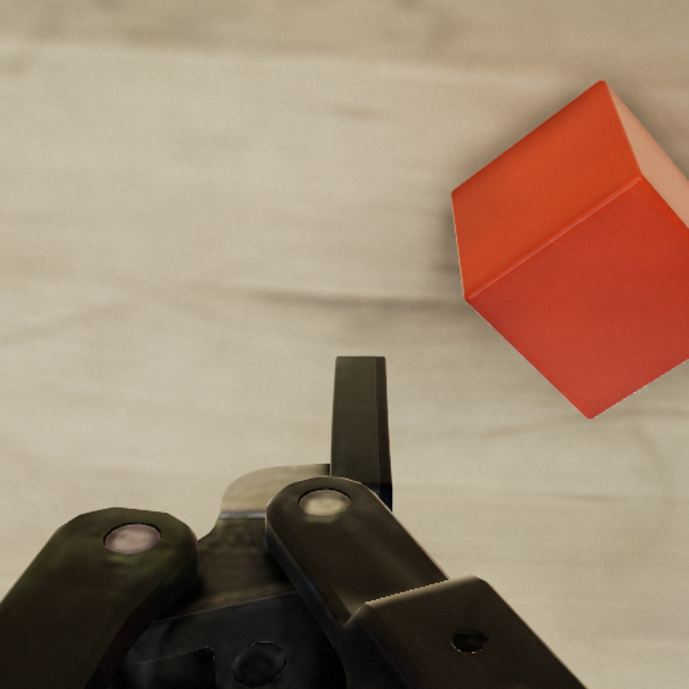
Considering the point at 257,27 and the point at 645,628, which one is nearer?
the point at 257,27

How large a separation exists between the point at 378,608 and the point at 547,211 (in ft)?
0.26

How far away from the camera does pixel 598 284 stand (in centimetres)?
16.1

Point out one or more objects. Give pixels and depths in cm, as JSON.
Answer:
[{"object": "red cube block", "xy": [558, 263], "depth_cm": 15.9}]

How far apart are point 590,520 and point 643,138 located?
0.285 feet

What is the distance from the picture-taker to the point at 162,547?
0.11 metres

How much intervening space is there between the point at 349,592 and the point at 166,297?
10.3cm

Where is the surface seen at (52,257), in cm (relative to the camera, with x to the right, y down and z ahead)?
(-4.7, -1.4, 19.5)

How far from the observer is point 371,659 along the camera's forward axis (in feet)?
0.32

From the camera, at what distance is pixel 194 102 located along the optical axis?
178mm

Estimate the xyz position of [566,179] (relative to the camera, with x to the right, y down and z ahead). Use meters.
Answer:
(0.030, -0.023, 0.163)

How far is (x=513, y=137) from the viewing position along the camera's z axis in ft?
0.59

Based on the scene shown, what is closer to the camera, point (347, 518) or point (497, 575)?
point (347, 518)

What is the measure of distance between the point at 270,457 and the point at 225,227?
5.0cm

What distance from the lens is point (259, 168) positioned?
18.5cm

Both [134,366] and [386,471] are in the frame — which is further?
[134,366]

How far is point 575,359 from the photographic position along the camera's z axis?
0.554 ft

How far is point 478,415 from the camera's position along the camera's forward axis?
215 mm
